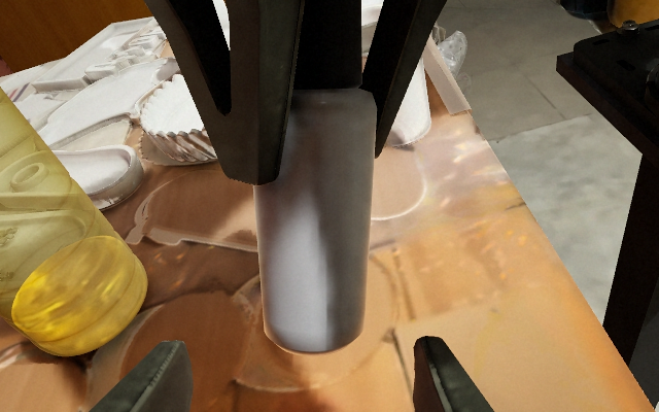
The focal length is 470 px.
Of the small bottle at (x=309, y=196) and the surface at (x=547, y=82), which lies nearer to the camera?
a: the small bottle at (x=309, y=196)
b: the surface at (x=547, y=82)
a: the small bottle at (x=309, y=196)
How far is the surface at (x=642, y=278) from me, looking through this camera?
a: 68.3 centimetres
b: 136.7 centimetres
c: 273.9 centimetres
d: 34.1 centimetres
d: 34.1 centimetres
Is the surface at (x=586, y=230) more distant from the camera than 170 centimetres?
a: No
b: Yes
a: No
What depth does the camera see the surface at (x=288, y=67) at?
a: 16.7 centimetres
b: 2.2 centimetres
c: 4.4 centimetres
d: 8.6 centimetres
d: 8.6 centimetres
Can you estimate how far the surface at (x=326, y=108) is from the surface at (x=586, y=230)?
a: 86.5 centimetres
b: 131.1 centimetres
b: 131.1 centimetres
